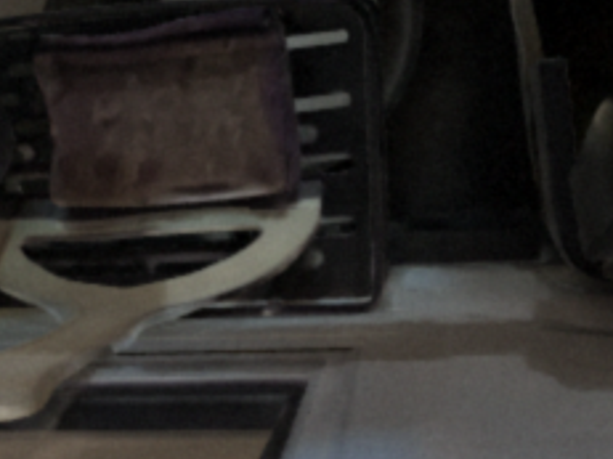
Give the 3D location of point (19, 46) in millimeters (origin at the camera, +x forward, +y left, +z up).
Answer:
(409, 137, 88)

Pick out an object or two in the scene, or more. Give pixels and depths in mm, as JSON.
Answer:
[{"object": "sponge", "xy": [226, 99], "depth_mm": 375}, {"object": "black rack", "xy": [362, 256], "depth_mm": 397}, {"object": "off-white long-handled utensil", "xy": [96, 317], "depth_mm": 344}]

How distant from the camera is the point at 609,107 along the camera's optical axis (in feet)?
0.778

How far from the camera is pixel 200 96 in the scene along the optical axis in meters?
0.377

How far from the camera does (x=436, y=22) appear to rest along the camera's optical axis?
0.571 meters

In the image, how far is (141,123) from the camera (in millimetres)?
381

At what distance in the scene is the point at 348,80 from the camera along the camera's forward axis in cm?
39.1

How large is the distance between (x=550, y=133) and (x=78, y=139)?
0.201 metres

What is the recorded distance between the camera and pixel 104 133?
1.253 feet

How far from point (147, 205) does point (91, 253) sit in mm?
48

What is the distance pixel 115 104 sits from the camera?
1.251ft

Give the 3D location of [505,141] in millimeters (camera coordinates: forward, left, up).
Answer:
(574, -128, 57)

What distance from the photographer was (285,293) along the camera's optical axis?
1.321ft
